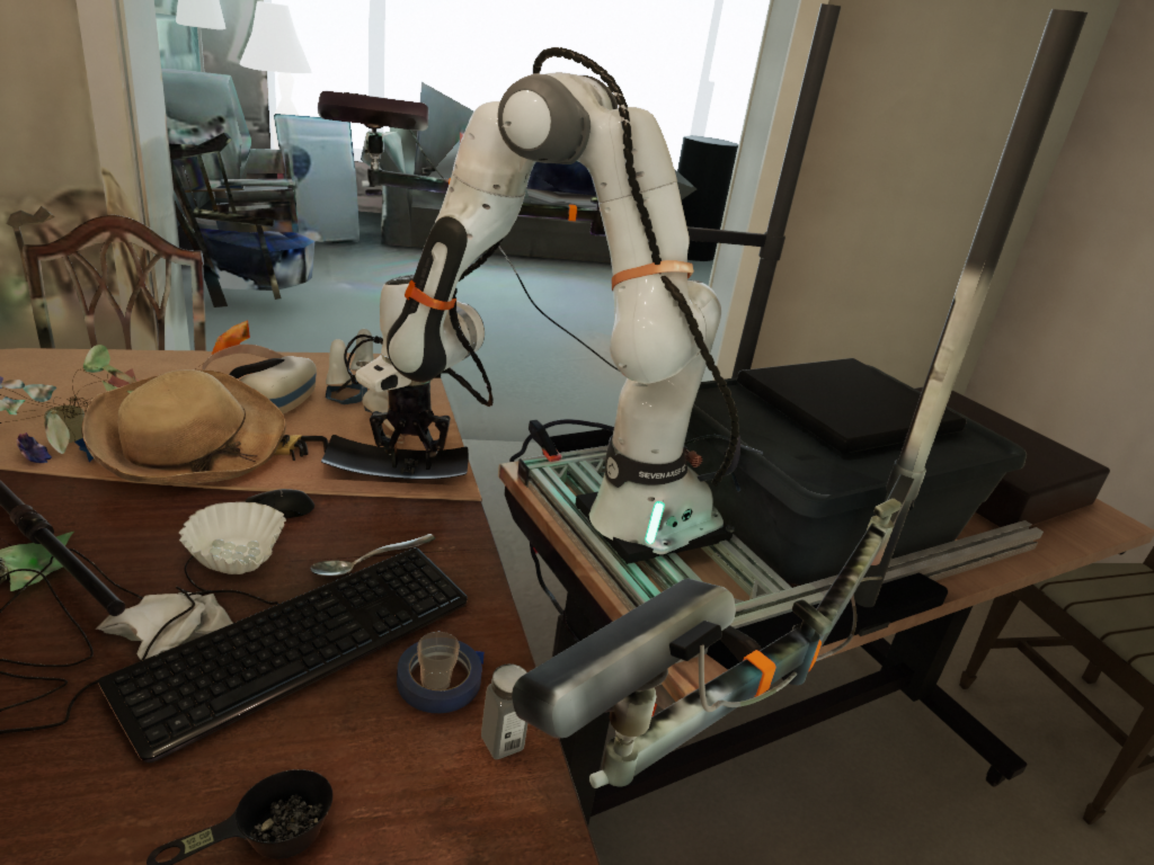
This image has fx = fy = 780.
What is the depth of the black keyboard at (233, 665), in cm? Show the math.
Actual size: about 44.4 cm
Endpoints: (120, 722), (436, 565)
Size in pixels = sqrt((436 - 120)^2 + (722 - 565)^2) = 353 px
Depth = focal length * actual size / size in pixels = 780 * 44.4 / 353 = 98.1 cm
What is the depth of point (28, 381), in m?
1.55
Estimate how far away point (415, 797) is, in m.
0.87
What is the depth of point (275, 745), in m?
0.90
